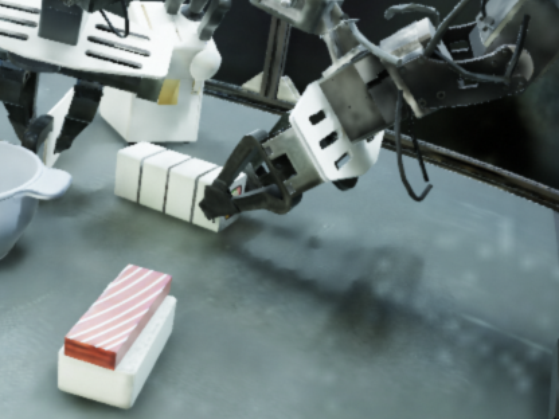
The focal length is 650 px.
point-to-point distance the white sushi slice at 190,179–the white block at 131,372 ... 21.2 cm
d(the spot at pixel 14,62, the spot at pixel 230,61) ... 47.6 cm
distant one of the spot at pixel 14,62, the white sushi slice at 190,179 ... the white sushi slice at 190,179
